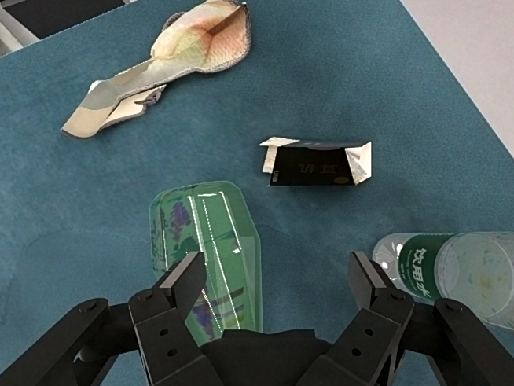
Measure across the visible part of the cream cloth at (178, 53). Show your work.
Real size ≈ 23.8 cm
Opposite edges: (73, 112), (249, 15)
Size in the image = √((249 − 73)² + (112 − 15)²) = 201 px
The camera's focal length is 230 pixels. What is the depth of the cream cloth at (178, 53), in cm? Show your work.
Depth = focal length × real size ÷ size in the image = 230 × 23.8 ÷ 201 = 27.2 cm
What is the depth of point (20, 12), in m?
0.323
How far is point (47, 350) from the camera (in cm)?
7.0
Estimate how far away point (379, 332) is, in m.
0.070
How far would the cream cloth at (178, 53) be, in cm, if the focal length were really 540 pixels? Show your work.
Depth = focal length × real size ÷ size in the image = 540 × 23.8 ÷ 201 = 63.9 cm
